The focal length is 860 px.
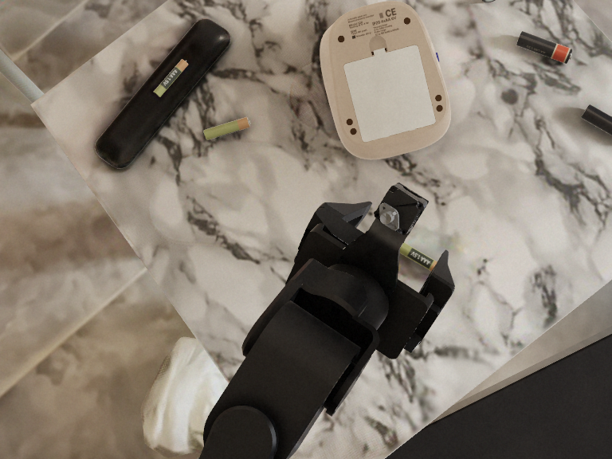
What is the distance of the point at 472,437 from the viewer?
0.936 metres

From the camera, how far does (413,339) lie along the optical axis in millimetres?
651

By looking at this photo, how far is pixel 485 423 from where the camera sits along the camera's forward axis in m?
0.937

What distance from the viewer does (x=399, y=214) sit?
1.862 ft

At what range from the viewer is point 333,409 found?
555 mm

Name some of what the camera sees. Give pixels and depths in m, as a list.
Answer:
- small green battery (208,133): 0.803 m
- blood pressure monitor (396,33): 0.749 m
- black elongated slab (202,39): 0.819 m
- white battery cover (399,77): 0.756 m

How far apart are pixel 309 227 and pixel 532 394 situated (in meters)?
0.420

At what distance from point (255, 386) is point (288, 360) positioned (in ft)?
0.089

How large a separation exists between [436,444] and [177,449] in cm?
36.5

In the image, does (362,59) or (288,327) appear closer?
(288,327)

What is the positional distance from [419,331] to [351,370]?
10.8cm

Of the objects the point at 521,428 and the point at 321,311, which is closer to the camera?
the point at 321,311

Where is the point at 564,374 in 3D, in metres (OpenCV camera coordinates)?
(0.282, 0.158, 0.938)

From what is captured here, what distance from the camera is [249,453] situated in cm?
53.6

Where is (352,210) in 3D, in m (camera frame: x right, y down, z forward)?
(0.036, -0.014, 0.666)

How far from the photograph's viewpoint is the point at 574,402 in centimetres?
93.1

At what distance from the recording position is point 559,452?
0.924 m

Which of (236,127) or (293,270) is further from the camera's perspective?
(236,127)
